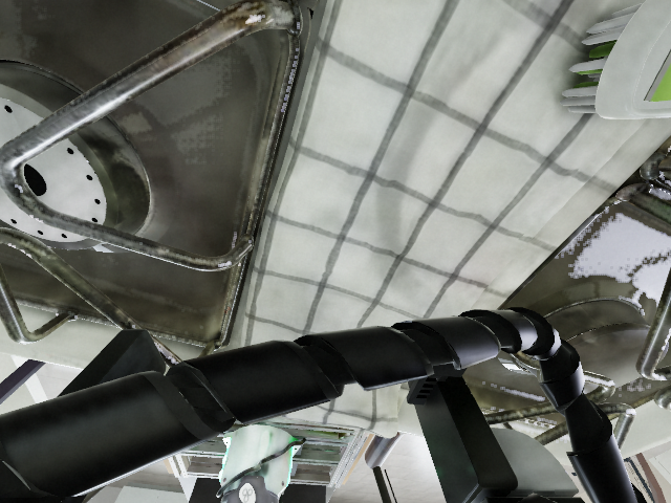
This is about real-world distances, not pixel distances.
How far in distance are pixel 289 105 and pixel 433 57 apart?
0.204 ft

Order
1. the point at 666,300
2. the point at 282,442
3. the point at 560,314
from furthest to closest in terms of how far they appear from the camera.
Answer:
the point at 282,442
the point at 560,314
the point at 666,300

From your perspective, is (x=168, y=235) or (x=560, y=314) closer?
(x=168, y=235)

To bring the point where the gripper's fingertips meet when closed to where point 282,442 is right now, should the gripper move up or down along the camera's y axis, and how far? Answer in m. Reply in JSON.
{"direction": "down", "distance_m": 0.407}

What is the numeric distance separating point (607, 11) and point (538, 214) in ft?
0.267

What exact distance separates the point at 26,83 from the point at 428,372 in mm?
193

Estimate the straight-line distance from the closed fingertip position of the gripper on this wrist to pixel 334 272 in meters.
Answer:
0.063

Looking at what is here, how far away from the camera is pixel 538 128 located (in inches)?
4.42

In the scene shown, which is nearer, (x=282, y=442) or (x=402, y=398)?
(x=402, y=398)

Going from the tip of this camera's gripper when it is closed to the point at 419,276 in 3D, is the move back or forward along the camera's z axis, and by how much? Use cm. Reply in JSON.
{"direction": "forward", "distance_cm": 6.2}

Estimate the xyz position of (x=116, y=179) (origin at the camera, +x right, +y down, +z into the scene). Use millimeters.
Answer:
(-115, -38, 120)

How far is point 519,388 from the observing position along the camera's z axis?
0.271 meters

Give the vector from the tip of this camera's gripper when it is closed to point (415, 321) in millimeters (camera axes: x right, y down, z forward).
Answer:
(34, -13, -42)

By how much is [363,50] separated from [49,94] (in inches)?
5.60

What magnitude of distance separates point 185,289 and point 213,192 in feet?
0.298

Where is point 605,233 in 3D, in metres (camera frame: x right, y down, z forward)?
(0.184, -0.013, 0.172)

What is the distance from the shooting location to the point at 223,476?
0.489 meters

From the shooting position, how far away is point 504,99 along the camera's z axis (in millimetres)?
106

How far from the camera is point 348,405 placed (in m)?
0.199

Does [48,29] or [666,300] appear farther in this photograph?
[666,300]

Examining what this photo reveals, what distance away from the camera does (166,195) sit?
0.143 meters

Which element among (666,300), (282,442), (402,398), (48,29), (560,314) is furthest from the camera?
(282,442)

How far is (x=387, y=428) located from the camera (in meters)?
0.210

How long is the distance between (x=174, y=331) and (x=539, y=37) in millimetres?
267

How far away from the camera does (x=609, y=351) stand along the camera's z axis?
0.185 m

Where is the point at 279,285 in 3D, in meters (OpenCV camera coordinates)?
(-0.037, 0.022, 0.151)

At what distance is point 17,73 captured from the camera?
10.3cm
